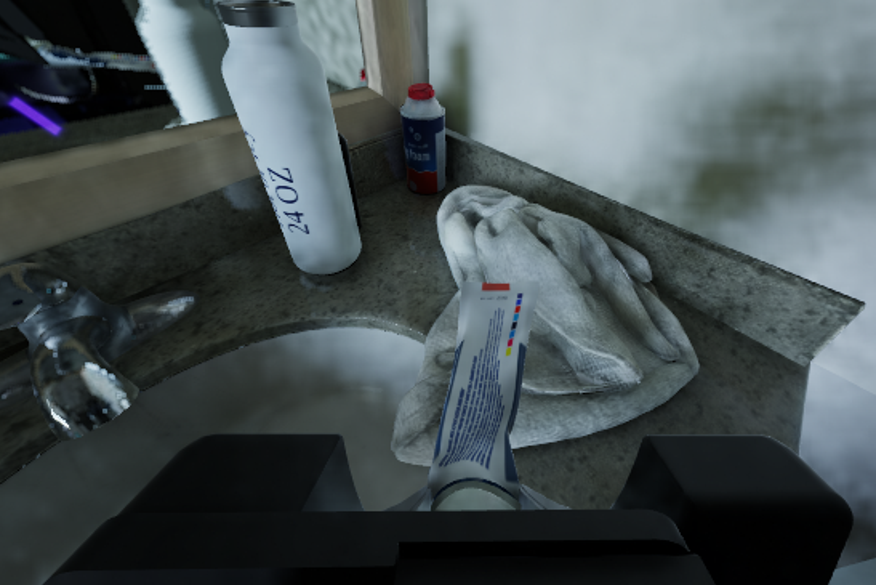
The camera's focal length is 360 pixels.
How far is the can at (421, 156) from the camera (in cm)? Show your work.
True size ≈ 13.6 cm
Edges: (421, 100), (421, 195)
Size in pixels = 195 − 100 = 95 px
Depth = focal length × true size ÷ size in pixels = 360 × 13.6 ÷ 95 = 51.5 cm
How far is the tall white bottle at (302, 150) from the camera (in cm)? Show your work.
True size ≈ 24.1 cm
Edges: (246, 0), (347, 269)
Size in pixels = √((347 − 246)² + (269 − 0)²) = 287 px
Depth = focal length × true size ÷ size in pixels = 360 × 24.1 ÷ 287 = 30.2 cm
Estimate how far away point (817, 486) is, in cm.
4.2
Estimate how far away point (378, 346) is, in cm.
39.5
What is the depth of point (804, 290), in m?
0.329
